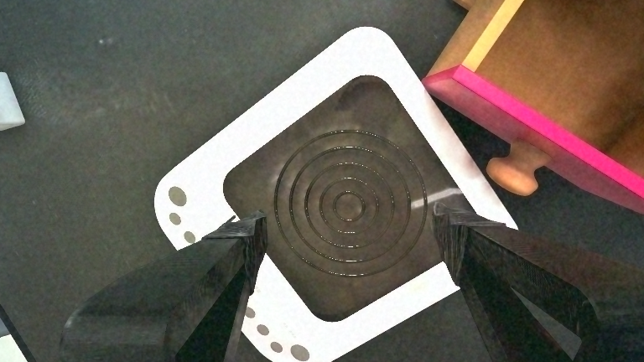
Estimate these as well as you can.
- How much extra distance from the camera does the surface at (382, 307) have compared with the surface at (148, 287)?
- approximately 141 mm
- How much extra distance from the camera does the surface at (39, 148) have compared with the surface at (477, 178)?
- approximately 62 mm
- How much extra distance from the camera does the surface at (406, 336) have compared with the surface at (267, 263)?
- approximately 37 mm
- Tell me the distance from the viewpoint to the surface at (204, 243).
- approximately 109 mm
